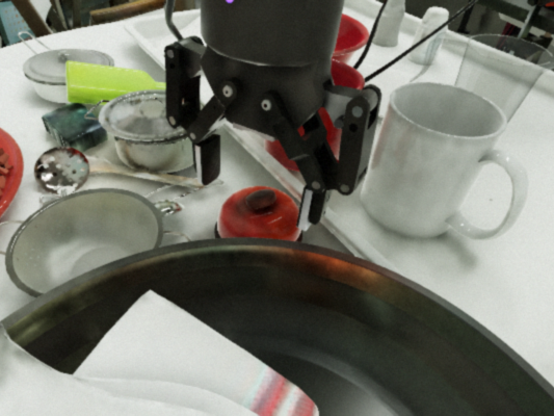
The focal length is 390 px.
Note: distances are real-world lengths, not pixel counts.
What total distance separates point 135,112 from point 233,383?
283 mm

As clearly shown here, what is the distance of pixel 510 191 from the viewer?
0.38 meters

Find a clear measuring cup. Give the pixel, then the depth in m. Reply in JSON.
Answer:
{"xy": [504, 63], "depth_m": 0.383}

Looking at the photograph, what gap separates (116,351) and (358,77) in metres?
0.30

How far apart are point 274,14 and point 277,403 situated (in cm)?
16.7

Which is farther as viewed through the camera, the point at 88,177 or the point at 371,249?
the point at 88,177

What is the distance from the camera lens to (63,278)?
0.26 m

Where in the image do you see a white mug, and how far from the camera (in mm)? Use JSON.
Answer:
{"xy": [410, 163], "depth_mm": 282}

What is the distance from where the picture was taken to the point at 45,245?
0.27m

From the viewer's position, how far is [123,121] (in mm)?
351

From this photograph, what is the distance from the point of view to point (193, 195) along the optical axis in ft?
1.14

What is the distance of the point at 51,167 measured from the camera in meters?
0.34

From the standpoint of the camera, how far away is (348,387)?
0.23 m

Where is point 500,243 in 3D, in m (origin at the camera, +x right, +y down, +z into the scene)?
(0.182, 0.029, 0.327)

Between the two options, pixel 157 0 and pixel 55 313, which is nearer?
pixel 55 313

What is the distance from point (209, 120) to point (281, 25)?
8.9 centimetres

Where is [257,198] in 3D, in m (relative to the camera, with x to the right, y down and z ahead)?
(-0.015, -0.007, 0.285)

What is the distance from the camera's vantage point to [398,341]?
0.765 feet

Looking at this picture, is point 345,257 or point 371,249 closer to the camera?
point 345,257
